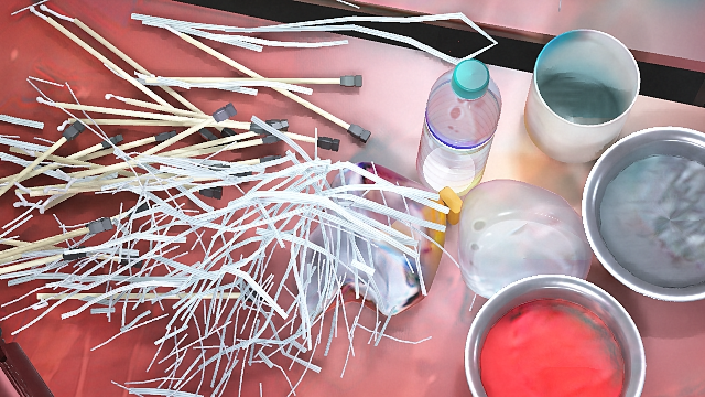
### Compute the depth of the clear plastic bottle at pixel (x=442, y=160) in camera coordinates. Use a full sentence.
The range from the camera to the clear plastic bottle at pixel (x=442, y=160) is 1.83 meters.

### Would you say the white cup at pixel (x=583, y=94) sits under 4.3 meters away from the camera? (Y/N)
Y

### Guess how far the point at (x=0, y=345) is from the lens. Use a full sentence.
The camera depth at the point at (x=0, y=345) is 1.46 meters.

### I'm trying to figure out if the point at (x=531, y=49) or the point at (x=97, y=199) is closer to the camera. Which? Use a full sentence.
Comparing the point at (x=531, y=49) with the point at (x=97, y=199), the nearer to the camera is the point at (x=97, y=199).

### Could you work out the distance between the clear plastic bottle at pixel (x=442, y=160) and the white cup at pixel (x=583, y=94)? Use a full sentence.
Taking depth into account, the clear plastic bottle at pixel (x=442, y=160) and the white cup at pixel (x=583, y=94) are 0.21 meters apart.

